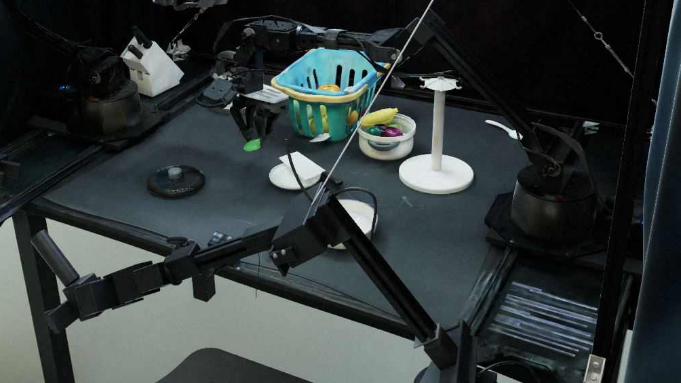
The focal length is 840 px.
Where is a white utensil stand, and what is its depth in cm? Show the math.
Location: (418, 173)
Edge pixels: (436, 77), (436, 193)
Apparent size = 193 - 77 = 116 px
Real size ≈ 21.4 cm
Depth = focal length · real size / apparent size = 840 · 21.4 / 116 = 155.0 cm
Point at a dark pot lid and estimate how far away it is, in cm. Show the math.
Location: (186, 179)
Edge pixels: (147, 181), (205, 181)
Apparent size = 205 - 147 = 58 px
Real size ≈ 11.3 cm
Depth = focal length · real size / apparent size = 840 · 11.3 / 58 = 163.7 cm
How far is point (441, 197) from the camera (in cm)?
153.9
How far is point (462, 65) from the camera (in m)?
1.359
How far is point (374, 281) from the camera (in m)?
0.938
